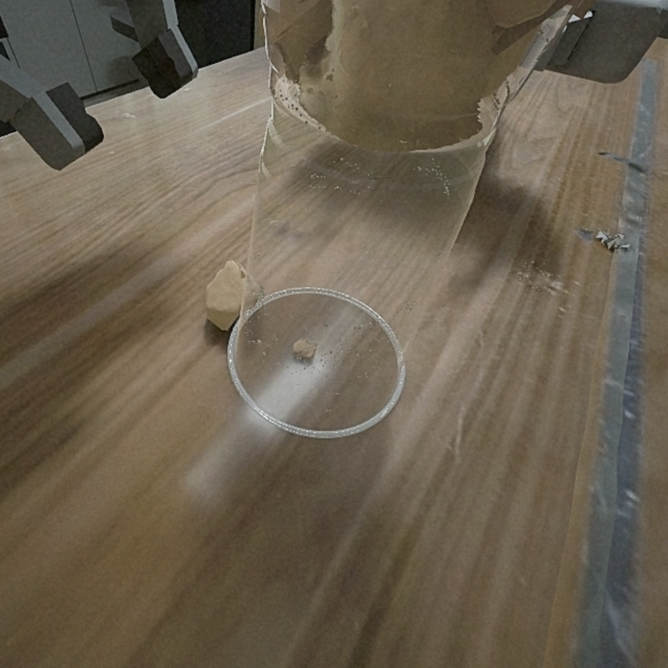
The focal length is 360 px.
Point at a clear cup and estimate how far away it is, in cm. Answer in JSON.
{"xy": [347, 305], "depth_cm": 11.2}
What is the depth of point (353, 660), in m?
0.122
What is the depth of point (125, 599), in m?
0.128
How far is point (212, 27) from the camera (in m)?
0.687
